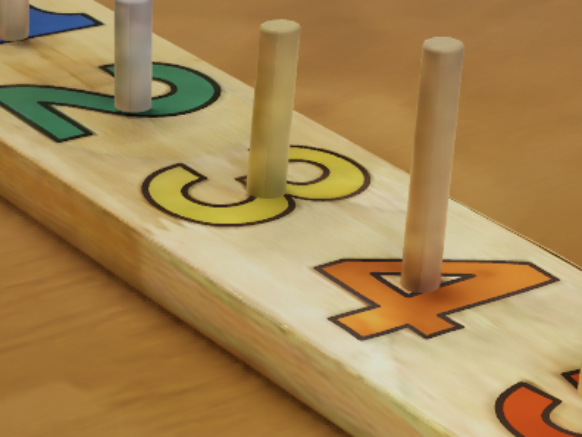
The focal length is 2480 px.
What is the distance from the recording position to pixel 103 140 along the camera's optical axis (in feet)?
1.433

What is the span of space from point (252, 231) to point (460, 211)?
3.7cm

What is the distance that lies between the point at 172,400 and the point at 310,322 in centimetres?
2.4

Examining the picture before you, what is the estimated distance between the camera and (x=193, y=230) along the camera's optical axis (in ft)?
1.330

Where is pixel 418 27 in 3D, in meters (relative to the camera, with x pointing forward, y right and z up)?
(0.535, 0.027, 0.041)

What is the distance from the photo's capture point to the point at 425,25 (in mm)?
536

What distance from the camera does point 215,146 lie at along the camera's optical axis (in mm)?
438

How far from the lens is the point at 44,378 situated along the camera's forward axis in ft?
1.252

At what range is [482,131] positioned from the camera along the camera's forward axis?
0.483 metres

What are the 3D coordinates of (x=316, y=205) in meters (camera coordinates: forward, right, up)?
(0.417, 0.004, 0.002)

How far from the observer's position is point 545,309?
0.387 metres

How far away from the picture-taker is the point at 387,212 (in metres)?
0.417

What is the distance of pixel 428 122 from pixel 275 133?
43 millimetres

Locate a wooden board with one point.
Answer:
[235,211]

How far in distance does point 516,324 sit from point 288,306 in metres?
0.035
